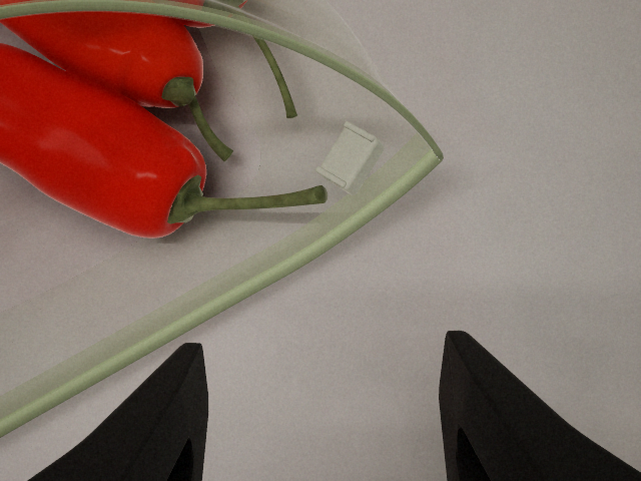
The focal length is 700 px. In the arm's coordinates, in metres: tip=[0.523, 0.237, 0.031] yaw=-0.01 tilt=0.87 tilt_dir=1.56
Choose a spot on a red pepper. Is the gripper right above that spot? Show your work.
Red pepper: at (84, 152)
Going straight down, the gripper lands at: (320, 411)
Error right in the picture ≈ -0.074 m
Error up in the picture ≈ 0.076 m
Picture right, in the arm's axes = (cos(yaw), sin(yaw)) = (cos(-0.01), sin(-0.01)) = (1.000, -0.010)
Picture up, in the arm's axes = (-sin(yaw), cos(yaw)) = (0.010, 1.000)
Move = error right × picture right + error up × picture up = -0.074 × (1.000, -0.010) + 0.076 × (0.010, 1.000) = (-0.073, 0.077) m
New position = tip + move = (0.523, 0.237) + (-0.073, 0.077) = (0.450, 0.314) m
Distance to move = √((-0.073)² + 0.077²) = 0.106 m
Lined up (within 0.02 m)? 0.106 ≥ 0.02, so no
